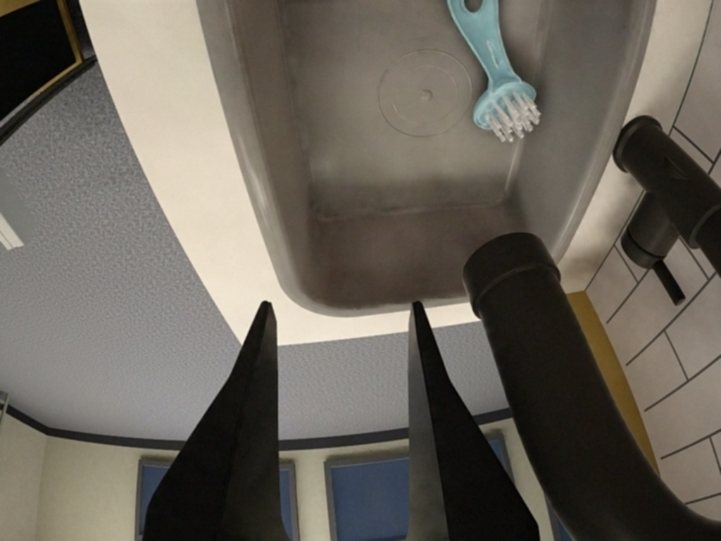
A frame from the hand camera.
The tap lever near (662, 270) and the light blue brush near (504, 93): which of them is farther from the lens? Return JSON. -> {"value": "light blue brush"}
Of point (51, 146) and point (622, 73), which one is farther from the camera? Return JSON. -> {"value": "point (51, 146)"}
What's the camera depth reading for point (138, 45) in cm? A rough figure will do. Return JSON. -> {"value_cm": 9}
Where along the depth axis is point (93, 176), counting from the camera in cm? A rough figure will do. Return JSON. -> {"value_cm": 77}
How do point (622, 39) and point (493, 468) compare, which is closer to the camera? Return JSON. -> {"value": "point (493, 468)"}
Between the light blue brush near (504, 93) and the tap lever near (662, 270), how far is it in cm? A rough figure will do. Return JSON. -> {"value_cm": 13}
